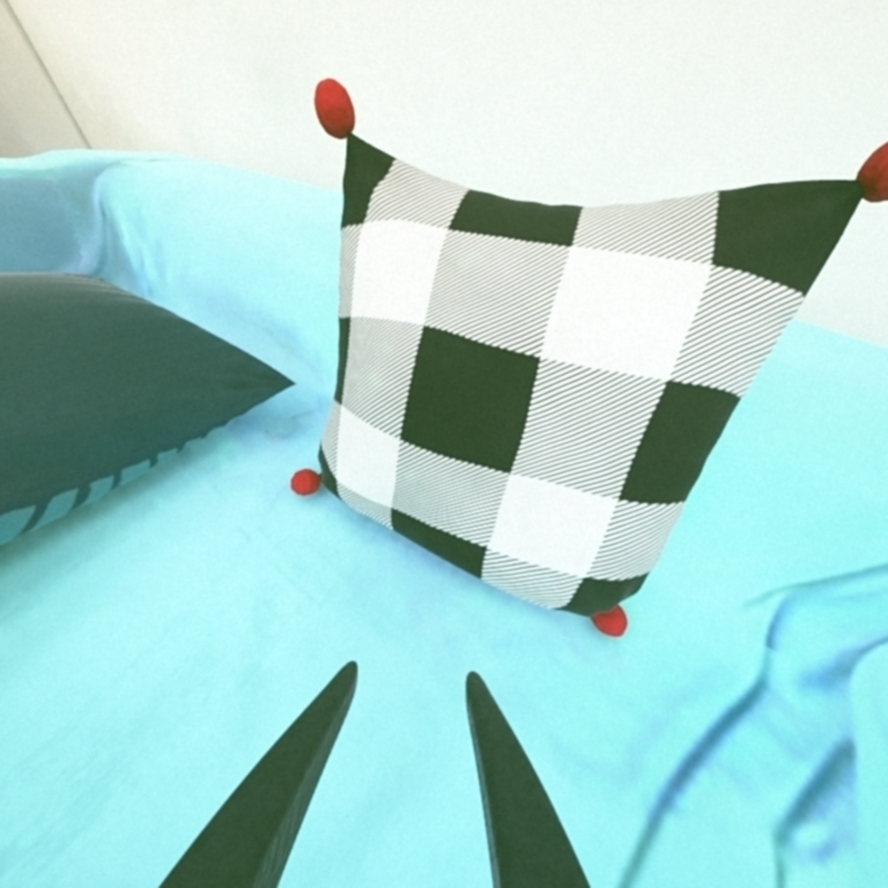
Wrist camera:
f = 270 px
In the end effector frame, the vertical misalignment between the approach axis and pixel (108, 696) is 9 centimeters down.
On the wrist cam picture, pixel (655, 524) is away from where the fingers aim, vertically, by 4 centimeters up.
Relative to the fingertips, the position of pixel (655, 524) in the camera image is higher.
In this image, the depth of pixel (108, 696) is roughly 20 centimeters.
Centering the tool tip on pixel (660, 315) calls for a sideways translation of 14 centimeters to the right.
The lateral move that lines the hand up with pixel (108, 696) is 24 centimeters to the left.
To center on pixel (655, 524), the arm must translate right.
